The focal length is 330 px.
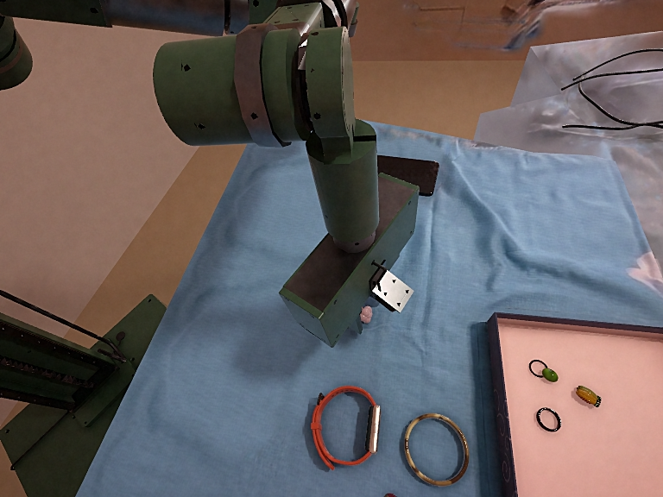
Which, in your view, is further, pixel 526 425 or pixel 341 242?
pixel 526 425

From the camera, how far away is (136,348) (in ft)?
3.19

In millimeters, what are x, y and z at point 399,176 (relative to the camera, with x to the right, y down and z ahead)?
(112, -119, 539)

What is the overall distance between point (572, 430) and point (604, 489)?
0.156 ft

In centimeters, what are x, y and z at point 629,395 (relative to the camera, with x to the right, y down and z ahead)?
(30.4, 15.0, 33.2)

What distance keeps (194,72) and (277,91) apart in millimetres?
42

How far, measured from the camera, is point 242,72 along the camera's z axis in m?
0.15

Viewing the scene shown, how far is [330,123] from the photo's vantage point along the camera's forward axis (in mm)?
162

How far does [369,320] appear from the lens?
0.41 meters

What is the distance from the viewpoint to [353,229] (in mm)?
237

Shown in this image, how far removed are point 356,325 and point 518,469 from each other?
0.20 meters

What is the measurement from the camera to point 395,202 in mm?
294

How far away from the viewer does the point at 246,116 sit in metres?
0.16

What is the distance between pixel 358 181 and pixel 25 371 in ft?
3.10

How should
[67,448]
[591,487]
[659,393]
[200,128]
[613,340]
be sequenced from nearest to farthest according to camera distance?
1. [200,128]
2. [591,487]
3. [659,393]
4. [613,340]
5. [67,448]

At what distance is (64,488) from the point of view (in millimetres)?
789

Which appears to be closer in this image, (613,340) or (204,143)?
(204,143)
